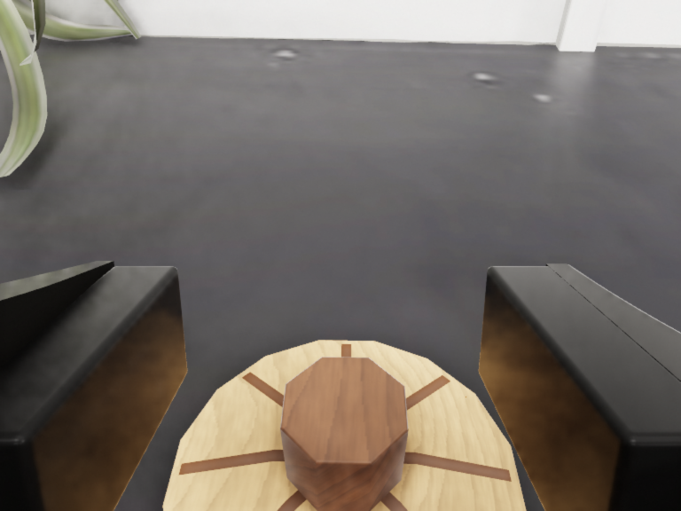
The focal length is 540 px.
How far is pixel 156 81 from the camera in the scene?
33.0 centimetres

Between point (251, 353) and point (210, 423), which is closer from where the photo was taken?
point (210, 423)

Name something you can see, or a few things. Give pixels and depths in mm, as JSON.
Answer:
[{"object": "green potted plant", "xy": [23, 13], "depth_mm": 360}]

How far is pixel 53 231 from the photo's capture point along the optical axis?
218 millimetres

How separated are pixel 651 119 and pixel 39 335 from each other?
31.6 cm

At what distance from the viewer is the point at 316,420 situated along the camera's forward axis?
93mm

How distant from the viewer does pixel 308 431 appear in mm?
91

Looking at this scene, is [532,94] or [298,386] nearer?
[298,386]

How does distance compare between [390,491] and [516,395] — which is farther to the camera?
[390,491]

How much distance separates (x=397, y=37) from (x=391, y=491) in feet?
1.125

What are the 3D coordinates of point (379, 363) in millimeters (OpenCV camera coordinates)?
(10, 26, 130)

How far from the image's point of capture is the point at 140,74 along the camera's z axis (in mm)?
338

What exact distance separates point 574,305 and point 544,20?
357mm

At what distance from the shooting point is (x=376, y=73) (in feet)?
1.111

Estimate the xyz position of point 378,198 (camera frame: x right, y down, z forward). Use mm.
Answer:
(16, -25, 235)

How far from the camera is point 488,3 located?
0.361m

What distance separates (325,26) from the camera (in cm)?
37.8

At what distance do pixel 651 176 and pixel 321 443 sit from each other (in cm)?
22.6
